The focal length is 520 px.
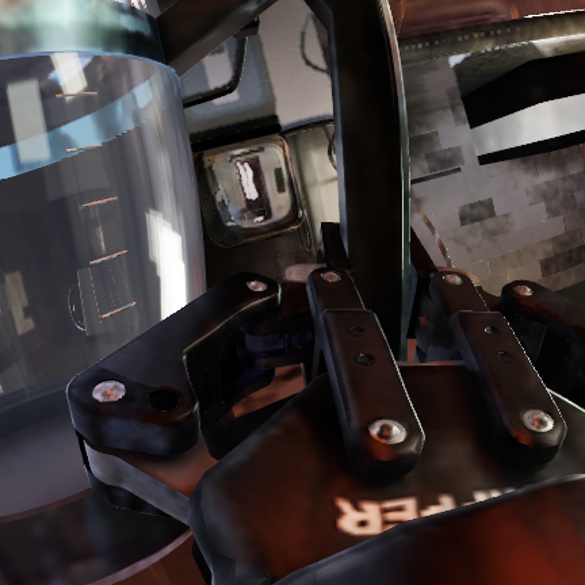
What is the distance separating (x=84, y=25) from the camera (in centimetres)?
9.8

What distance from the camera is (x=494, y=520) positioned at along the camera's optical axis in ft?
0.13

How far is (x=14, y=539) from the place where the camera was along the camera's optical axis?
101 mm

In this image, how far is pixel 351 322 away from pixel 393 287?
4.4 centimetres

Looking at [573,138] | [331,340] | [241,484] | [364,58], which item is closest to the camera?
[241,484]

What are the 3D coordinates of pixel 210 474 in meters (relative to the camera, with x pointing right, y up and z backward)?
(-0.012, -0.028, -0.075)

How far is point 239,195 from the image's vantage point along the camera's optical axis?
777 millimetres

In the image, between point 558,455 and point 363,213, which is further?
point 363,213

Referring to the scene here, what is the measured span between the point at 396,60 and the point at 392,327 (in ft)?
0.25

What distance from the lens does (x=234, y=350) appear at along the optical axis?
13.5 centimetres

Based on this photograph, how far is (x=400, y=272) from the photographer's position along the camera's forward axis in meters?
0.14

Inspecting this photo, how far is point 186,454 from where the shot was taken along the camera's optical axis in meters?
0.09

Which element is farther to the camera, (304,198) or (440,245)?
(304,198)

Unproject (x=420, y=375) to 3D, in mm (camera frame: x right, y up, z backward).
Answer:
(25, -17, -98)

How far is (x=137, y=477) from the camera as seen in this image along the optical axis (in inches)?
3.25

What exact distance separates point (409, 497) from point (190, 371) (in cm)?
4.9

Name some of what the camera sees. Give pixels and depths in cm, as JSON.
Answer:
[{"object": "coffee pot", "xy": [133, 566], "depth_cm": 11.6}]
